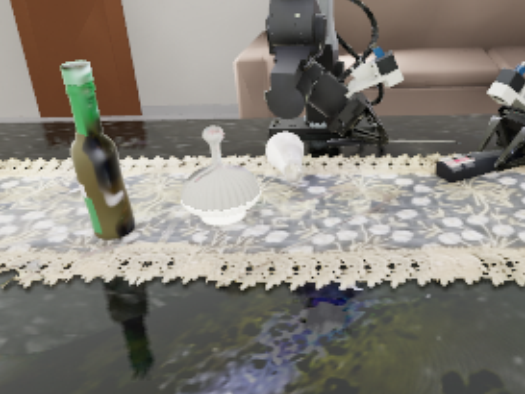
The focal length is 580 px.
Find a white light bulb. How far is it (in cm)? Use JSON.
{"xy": [289, 150], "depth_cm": 88.4}
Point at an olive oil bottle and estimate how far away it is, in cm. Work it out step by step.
Location: (93, 162)
Edge pixels: (75, 84), (116, 238)
Apparent size = sqrt((116 - 75)^2 + (238 - 84)^2) = 159 px
Actual size: about 19.7 cm
Depth = focal length * actual size / apparent size = 580 * 19.7 / 159 = 71.9 cm
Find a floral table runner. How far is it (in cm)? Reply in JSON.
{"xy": [45, 216], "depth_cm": 81.1}
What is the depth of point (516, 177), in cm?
85.7
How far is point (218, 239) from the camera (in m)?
0.730
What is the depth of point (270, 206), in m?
0.807
